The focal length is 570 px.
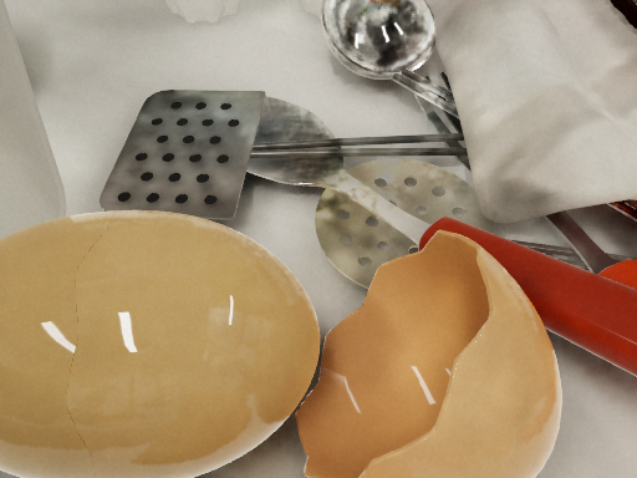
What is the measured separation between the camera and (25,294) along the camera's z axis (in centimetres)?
7.6

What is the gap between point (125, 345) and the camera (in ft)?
0.242

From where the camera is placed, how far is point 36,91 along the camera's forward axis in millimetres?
172

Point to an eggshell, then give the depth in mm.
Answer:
[469, 349], 71 mm

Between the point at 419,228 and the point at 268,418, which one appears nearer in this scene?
the point at 268,418

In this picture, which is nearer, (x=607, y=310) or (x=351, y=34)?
(x=607, y=310)

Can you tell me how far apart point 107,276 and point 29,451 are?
26 millimetres

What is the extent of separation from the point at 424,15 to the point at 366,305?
0.345 feet

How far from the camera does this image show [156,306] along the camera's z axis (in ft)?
0.248

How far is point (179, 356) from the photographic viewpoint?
0.075 metres

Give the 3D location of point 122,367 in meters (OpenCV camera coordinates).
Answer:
(-0.025, 0.016, 0.073)

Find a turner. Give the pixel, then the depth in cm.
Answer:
(151,171), 14.1 cm

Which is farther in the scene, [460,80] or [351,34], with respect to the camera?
[351,34]

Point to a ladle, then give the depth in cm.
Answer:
(409, 26), 17.9 cm

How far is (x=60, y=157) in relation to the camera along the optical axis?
15.5cm

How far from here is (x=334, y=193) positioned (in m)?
0.141

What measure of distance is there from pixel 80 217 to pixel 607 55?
124 millimetres

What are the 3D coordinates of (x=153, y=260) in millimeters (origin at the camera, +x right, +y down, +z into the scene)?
(-23, 3, 79)

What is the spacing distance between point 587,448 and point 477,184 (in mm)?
62

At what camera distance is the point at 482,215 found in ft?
0.448
